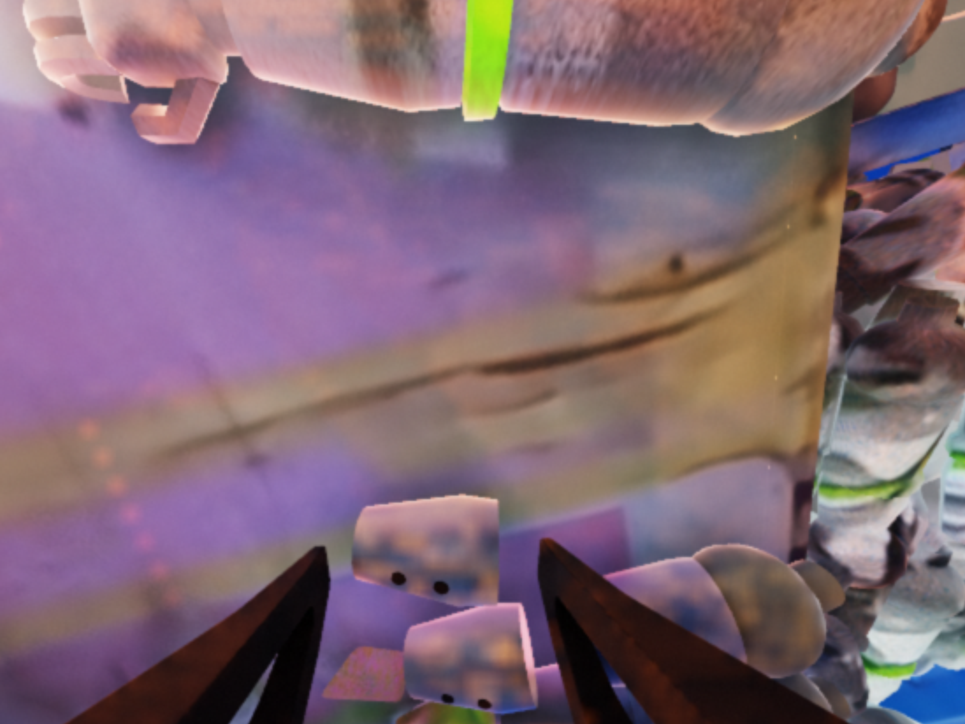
the spot at pixel (911, 301) fingertip range: 0.208 m
fingertip plane to the spot at pixel (837, 612): 0.057 m
tool-frame up/down offset to the spot at pixel (837, 612): down 0.098 m
forward gap from fingertips along the gripper's pointing direction to the spot at pixel (909, 696): 0.091 m
